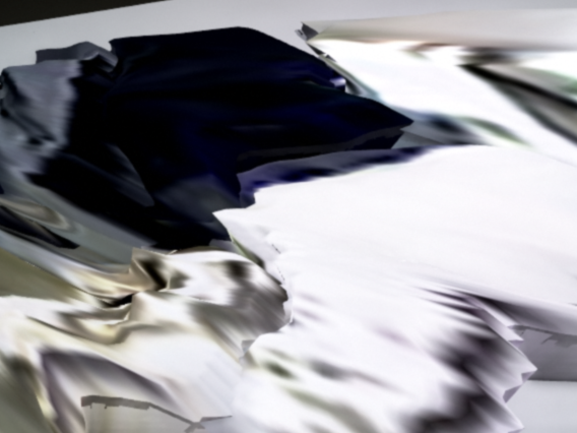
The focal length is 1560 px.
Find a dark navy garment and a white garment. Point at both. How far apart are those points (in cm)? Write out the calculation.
Dark navy garment: at (221, 91), depth: about 226.5 cm
White garment: at (379, 266), depth: about 197.0 cm
Gap in the image plane: about 32.9 cm
Depth gap = 226.5 - 197.0 = 29.5 cm
Total distance = sqrt(gap in the image plane^2 + depth gap^2) = sqrt(32.9^2 + 29.5^2) = 44.2 cm
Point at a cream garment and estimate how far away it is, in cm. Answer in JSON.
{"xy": [87, 330], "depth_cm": 187.9}
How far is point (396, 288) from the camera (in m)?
1.891
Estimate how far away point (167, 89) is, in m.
2.263
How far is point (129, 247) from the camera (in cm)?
211.9
